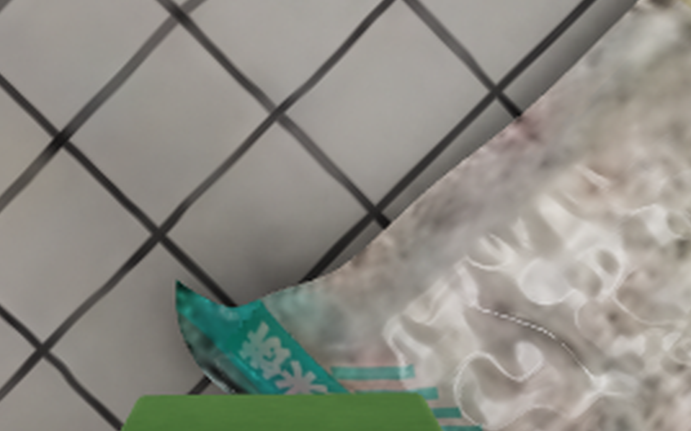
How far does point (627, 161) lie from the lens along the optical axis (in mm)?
225

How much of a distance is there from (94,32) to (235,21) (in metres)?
0.039

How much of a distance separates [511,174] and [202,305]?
8.6cm

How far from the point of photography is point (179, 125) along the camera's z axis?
0.250 metres

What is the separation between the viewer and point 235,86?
0.822ft

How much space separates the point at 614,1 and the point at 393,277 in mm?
100

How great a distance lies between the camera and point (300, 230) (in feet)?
0.841

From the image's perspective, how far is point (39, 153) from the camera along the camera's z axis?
248 millimetres

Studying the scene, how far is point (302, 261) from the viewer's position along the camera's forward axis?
25.7cm

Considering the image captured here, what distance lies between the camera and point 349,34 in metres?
0.252

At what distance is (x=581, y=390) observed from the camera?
0.748 ft

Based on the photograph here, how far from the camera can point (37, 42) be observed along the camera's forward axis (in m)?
0.245

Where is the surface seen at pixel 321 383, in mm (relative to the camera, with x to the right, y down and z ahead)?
(-6, 42, 229)

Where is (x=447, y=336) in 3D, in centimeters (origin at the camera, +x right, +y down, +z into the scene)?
(2.5, 3.0, 22.5)

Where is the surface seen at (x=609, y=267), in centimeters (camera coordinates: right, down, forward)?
(6.3, 1.3, 22.4)
